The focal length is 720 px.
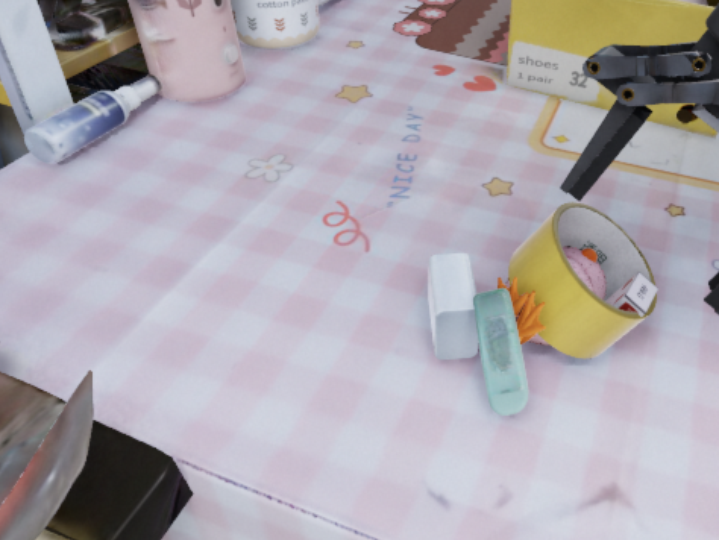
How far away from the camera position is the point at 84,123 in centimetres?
61.8

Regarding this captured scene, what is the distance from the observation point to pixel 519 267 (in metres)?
0.414

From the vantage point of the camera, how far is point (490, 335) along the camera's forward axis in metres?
0.393

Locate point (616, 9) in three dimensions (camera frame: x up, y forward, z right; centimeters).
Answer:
(22.8, 58.0, 22.5)

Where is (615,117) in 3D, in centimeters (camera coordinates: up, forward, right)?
(7.2, 31.7, 12.1)

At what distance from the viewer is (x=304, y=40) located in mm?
763

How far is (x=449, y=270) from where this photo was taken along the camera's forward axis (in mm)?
430

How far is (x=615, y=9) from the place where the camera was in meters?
0.581

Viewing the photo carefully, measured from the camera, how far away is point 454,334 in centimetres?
42.0

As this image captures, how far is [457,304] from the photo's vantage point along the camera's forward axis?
409mm

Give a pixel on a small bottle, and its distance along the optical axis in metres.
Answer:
(91, 114), 0.624 metres
